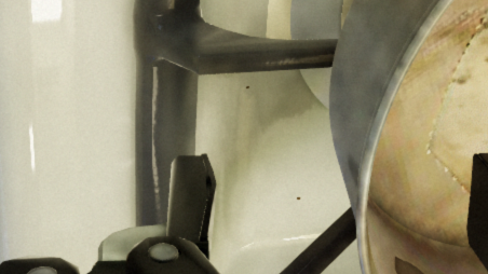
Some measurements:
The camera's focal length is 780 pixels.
sideways move to the point at (447, 214) - 52 mm right
hand move to the point at (361, 85) - 9 mm right, 15 mm up and 23 mm forward
jaw tips to the point at (447, 214) forward along the approach axis - 74 mm
